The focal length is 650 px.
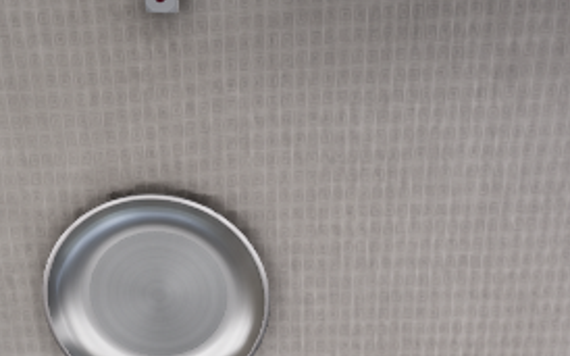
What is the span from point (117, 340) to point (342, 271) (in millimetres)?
150

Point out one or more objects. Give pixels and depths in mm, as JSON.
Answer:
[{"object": "silver metal plate", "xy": [198, 294], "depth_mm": 402}]

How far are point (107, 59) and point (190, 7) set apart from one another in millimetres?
55

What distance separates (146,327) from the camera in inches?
15.99

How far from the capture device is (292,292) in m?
0.406

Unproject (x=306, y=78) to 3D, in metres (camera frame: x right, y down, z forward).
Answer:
(0.012, -0.056, 0.372)

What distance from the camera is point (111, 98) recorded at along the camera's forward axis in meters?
0.369

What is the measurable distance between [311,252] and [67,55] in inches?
7.21

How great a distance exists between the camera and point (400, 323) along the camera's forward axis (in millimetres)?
415

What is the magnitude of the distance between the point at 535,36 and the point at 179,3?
19.6cm

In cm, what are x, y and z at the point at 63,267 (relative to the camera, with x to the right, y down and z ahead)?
(-13.6, 5.5, 38.7)

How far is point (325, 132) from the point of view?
380 mm

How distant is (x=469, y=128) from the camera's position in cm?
38.4

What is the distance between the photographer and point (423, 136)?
15.11 inches

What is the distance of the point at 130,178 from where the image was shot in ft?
1.253
